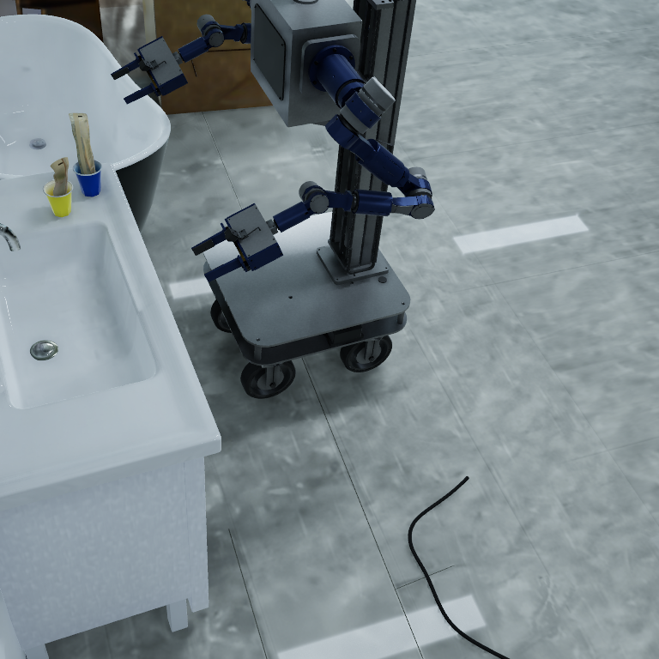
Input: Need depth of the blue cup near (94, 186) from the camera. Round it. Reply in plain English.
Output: The depth is 2.4 m.
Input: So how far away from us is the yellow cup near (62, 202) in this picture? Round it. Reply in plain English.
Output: 2.3 m, roughly.
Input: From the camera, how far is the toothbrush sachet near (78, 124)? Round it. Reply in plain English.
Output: Roughly 2.4 m.
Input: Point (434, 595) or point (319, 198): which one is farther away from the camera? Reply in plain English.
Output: Point (434, 595) is further.
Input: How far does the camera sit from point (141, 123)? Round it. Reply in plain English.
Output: About 3.2 m.
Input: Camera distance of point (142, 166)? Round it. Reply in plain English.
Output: 2.8 m or so.
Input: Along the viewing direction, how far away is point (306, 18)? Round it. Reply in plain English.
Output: It's 2.2 m away.
